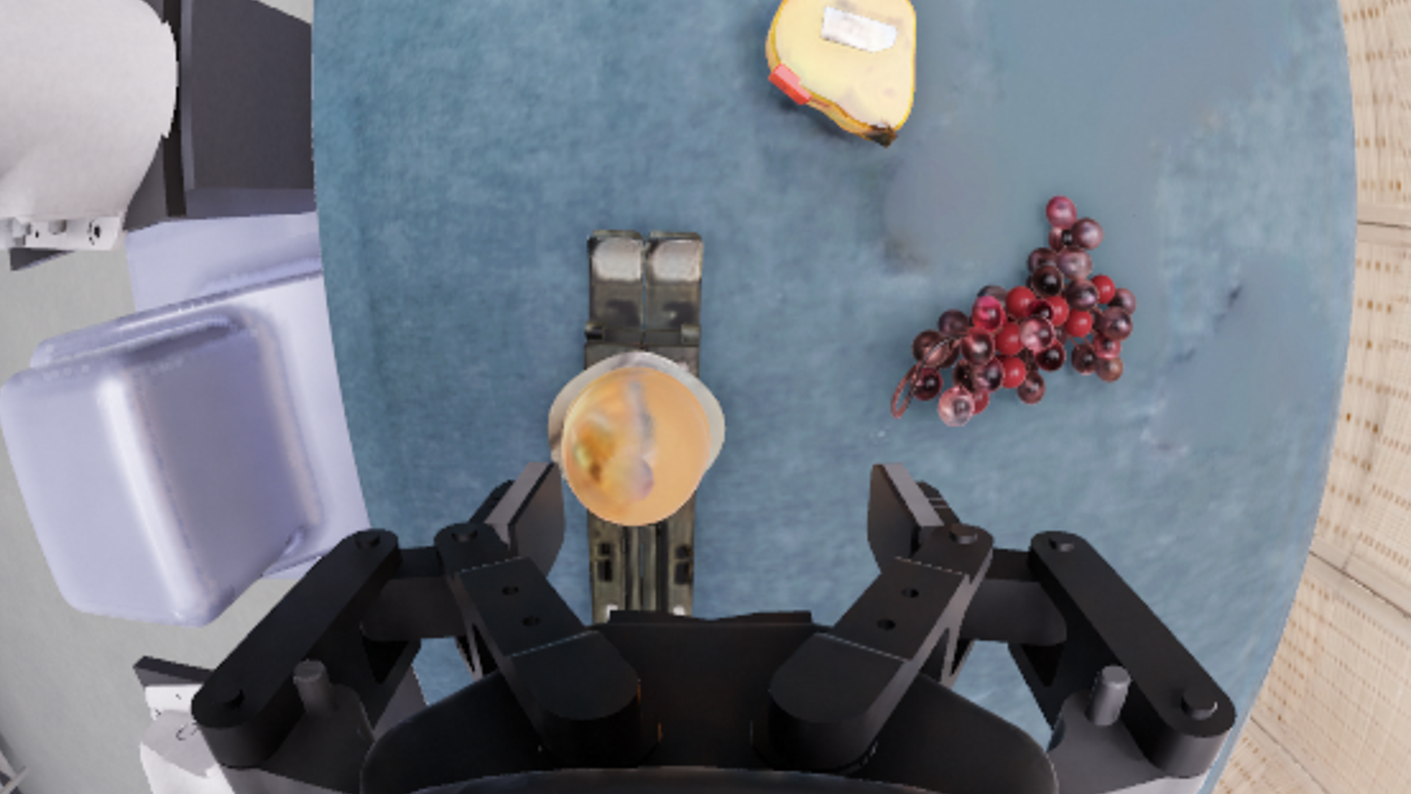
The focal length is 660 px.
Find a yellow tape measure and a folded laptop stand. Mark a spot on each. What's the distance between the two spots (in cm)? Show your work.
Yellow tape measure: at (850, 29), depth: about 27.4 cm
Folded laptop stand: at (623, 277), depth: about 31.4 cm
Difference in the image plane: about 15.4 cm
Depth difference = 31.4 - 27.4 = 4.0 cm
Total distance = sqrt(difference in the image plane^2 + depth difference^2) = sqrt(15.4^2 + 4.0^2) = 15.9 cm
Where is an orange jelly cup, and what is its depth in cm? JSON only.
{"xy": [654, 407], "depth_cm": 27.3}
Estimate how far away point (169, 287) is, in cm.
64.3
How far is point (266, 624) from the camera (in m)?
0.077
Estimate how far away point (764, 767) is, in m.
0.062
